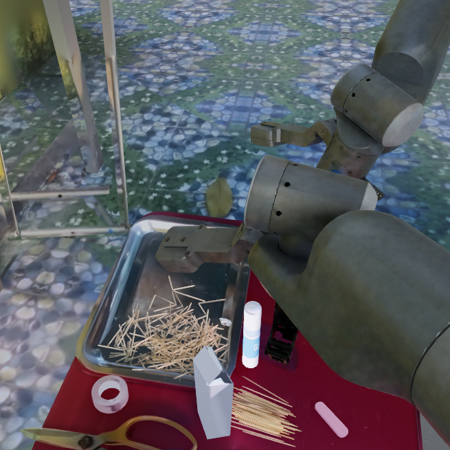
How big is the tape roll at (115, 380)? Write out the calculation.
Real size ≈ 4.6 cm
Edges: (109, 375), (109, 413)
Apparent size = 413 - 375 = 38 px
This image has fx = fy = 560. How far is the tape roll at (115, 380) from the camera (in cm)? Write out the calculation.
Depth = focal length · real size / apparent size = 560 · 4.6 / 38 = 67.8 cm
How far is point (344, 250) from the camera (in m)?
0.32
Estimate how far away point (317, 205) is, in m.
0.39
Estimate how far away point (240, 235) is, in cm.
47.3
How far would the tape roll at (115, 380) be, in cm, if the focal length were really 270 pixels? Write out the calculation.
Depth = focal length · real size / apparent size = 270 · 4.6 / 38 = 32.7 cm
